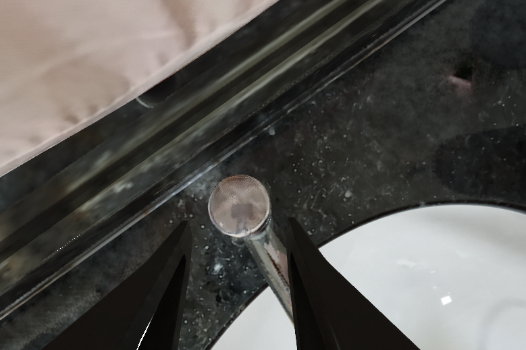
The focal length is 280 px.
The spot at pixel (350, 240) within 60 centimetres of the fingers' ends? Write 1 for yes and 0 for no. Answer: 1
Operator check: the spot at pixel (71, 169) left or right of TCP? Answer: left
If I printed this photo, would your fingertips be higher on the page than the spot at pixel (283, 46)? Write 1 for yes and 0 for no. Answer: 0
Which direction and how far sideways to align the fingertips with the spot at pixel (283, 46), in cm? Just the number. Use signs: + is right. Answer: +2.5
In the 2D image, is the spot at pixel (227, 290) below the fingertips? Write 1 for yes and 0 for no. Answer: 1
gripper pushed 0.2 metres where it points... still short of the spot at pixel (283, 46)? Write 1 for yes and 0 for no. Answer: 0
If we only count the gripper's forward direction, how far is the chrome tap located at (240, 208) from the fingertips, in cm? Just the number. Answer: 1.0
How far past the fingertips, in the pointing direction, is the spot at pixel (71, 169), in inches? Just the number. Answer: 0.7
